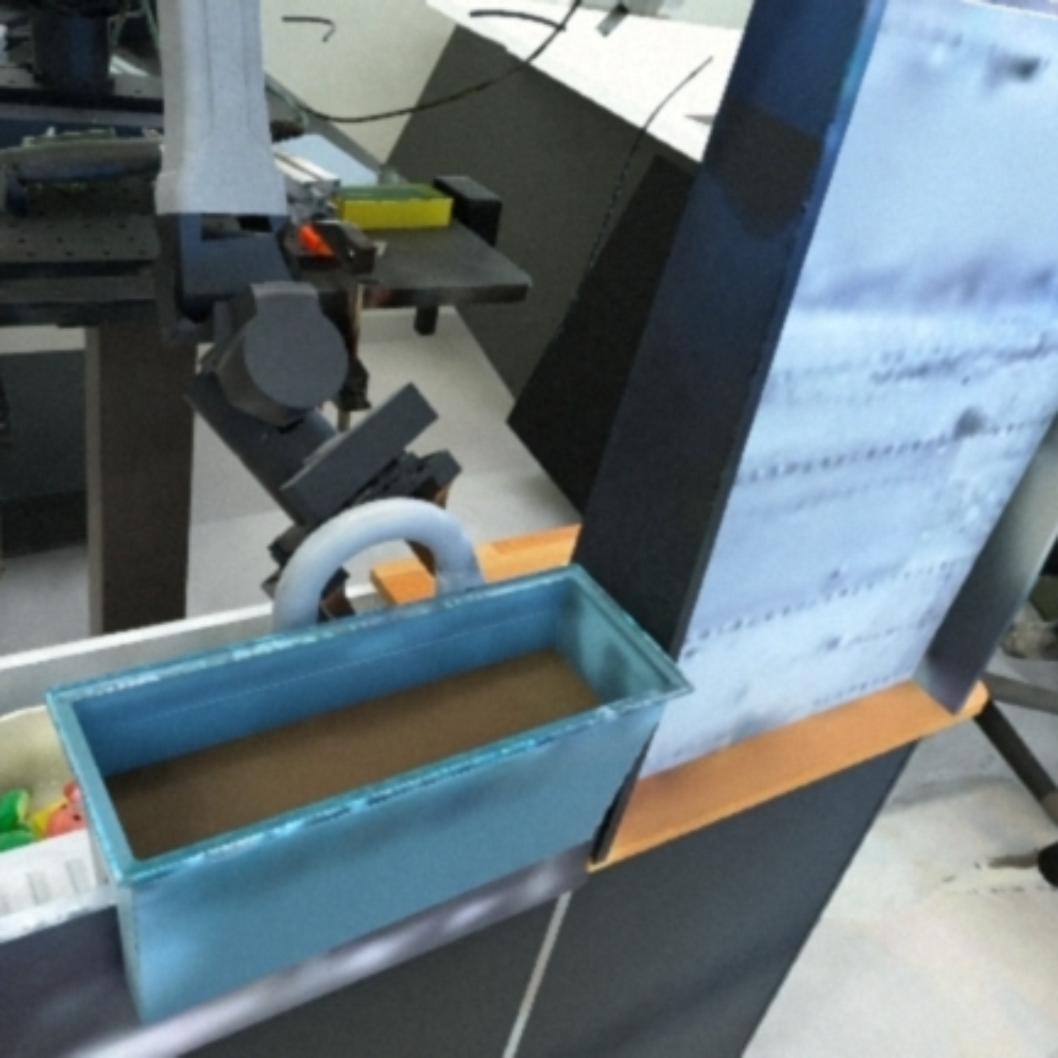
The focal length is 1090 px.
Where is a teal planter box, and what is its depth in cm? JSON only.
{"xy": [483, 765], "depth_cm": 44.1}
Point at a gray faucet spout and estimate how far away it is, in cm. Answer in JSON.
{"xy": [351, 535], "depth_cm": 48.1}
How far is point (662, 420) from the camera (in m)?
0.523
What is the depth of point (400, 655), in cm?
51.7
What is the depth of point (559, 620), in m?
0.571
